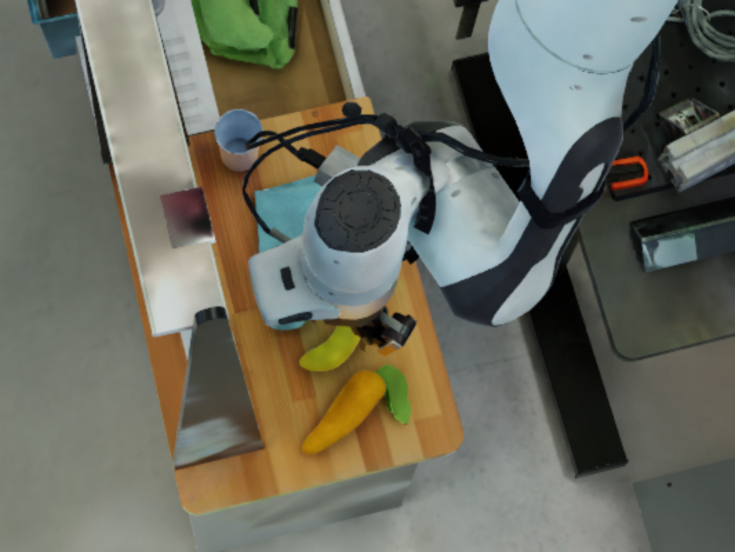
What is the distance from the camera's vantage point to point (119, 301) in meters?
2.49

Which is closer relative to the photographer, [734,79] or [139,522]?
[734,79]

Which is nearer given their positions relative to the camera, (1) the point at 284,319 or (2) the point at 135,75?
(2) the point at 135,75

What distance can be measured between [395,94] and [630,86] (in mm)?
795

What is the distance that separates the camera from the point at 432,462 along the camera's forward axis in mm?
2451

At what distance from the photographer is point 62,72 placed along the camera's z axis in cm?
258.6

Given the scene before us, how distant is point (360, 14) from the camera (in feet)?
8.64

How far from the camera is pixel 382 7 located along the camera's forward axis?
2640mm

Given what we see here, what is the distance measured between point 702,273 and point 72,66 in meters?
1.12

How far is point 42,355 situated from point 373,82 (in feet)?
1.96

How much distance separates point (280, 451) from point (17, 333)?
72.6 centimetres

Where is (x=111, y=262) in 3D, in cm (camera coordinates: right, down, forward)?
(-34.8, -1.8, 250.8)

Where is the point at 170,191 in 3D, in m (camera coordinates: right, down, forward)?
(-0.154, -0.066, 1.445)

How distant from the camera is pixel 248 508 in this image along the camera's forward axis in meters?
2.16

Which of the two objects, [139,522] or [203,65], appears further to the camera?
[139,522]

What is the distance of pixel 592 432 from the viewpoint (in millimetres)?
2431

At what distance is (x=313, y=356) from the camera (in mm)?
1865
